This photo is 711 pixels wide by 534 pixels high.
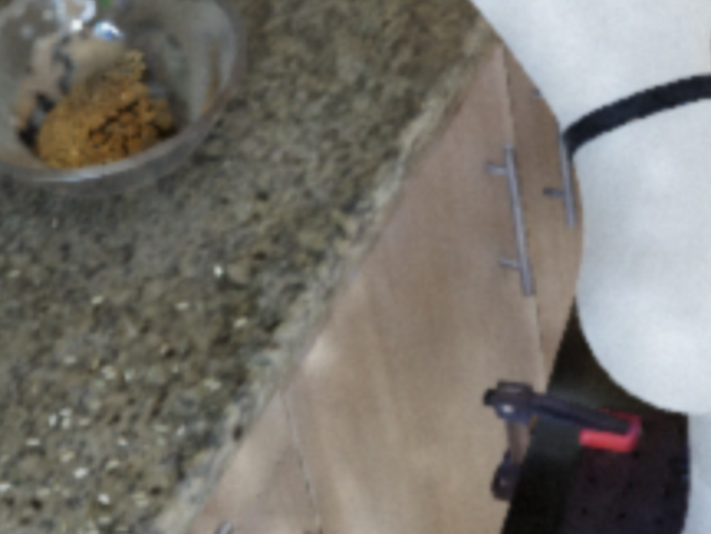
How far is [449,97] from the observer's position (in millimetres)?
1657

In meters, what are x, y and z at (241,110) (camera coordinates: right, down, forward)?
(-0.091, -0.125, 1.668)

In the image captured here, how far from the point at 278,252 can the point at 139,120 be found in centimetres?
18.6

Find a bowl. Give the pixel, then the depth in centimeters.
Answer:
(80, 18), 170.4 centimeters

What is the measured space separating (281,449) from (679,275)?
0.68m

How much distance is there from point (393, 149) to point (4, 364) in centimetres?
33.9

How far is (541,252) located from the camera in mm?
2056

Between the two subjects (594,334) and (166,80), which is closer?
(594,334)

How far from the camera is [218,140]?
164.9 centimetres

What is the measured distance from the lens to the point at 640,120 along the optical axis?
1006mm

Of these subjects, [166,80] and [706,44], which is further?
[166,80]

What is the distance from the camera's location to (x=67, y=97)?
1.70m

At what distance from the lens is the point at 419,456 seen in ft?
6.21

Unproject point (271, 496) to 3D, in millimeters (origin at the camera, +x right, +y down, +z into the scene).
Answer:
(-65, 177, 1622)

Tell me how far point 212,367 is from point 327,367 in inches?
7.09

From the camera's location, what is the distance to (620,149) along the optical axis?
1012mm

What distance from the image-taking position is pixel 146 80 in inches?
67.14
